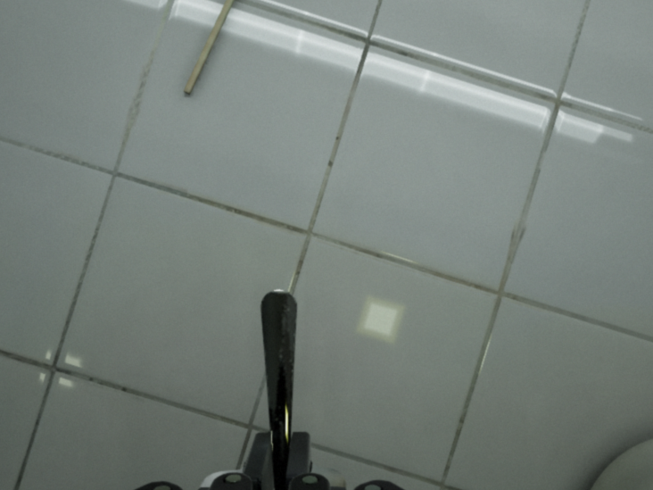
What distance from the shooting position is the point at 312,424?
0.909 feet

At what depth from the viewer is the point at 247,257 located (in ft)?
0.910

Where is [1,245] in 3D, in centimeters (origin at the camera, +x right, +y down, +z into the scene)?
(-17.7, 0.1, 27.4)

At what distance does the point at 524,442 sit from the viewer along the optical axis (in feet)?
0.919

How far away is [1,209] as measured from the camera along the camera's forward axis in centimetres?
27.4

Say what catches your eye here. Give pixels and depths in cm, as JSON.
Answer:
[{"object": "wooden stick", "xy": [223, 18], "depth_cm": 27.5}, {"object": "silver spoon", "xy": [274, 332], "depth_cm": 18.7}]

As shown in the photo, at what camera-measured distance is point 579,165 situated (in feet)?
0.928

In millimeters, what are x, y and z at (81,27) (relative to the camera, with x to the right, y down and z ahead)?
(-134, -119, 277)

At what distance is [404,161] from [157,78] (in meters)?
0.143

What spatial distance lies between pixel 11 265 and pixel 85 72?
0.113 m

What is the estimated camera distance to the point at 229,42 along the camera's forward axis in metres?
0.279

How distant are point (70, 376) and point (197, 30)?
0.660ft

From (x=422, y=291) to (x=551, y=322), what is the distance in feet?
0.243

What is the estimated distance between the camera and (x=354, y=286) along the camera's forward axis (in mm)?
279

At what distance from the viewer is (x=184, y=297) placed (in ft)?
0.906
